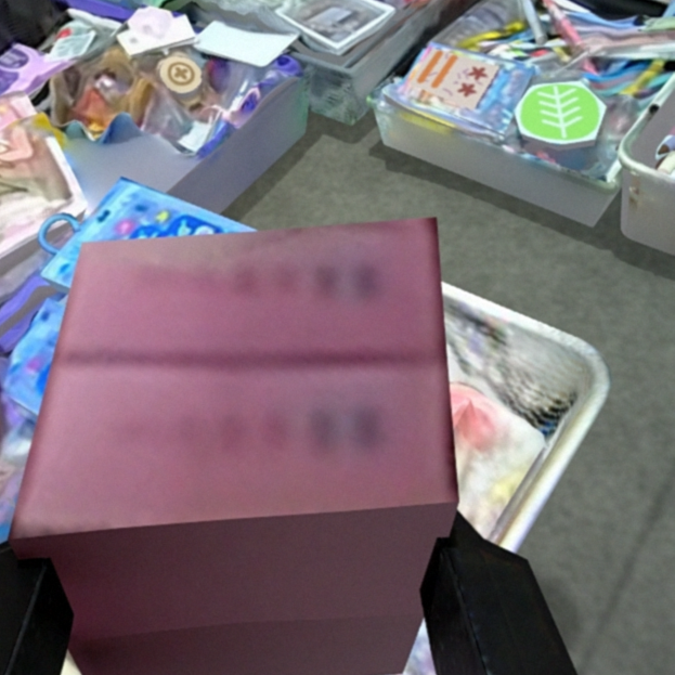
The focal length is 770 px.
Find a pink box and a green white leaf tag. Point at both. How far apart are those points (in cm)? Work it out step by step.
Pink box: pixel (237, 490), depth ≈ 11.2 cm
Green white leaf tag: pixel (569, 112), depth ≈ 65.7 cm
Difference across the image ≈ 34.8 cm
Depth difference = 65.7 − 11.2 = 54.5 cm
Straight-line distance = √(difference across the image² + depth difference²) = √(34.8² + 54.5²) = 64.7 cm
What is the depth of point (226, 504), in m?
0.111
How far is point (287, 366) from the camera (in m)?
0.124
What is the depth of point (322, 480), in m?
0.113
